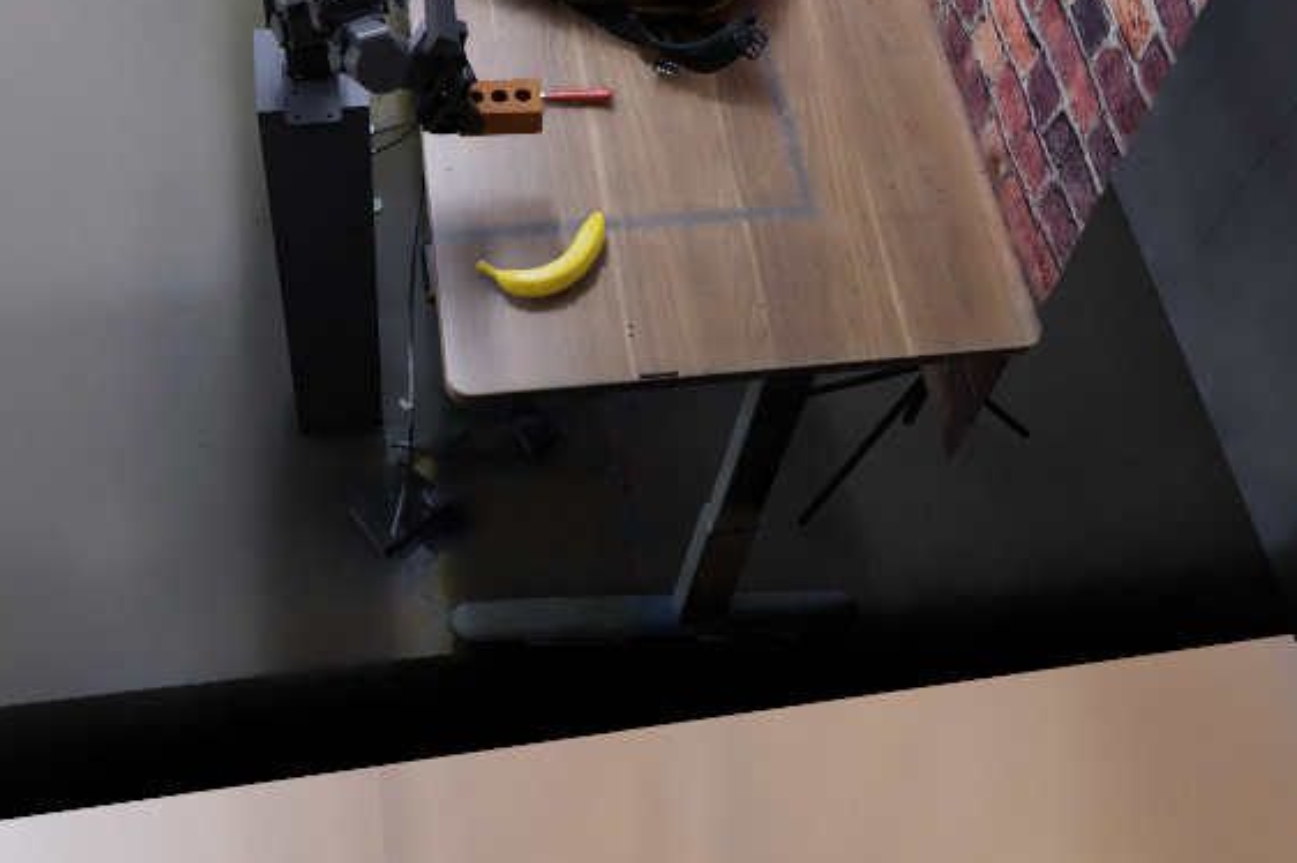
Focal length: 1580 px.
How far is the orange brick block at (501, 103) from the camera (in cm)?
188.0
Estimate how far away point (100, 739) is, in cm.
236.8
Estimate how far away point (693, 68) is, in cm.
210.1
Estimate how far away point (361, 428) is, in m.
2.718
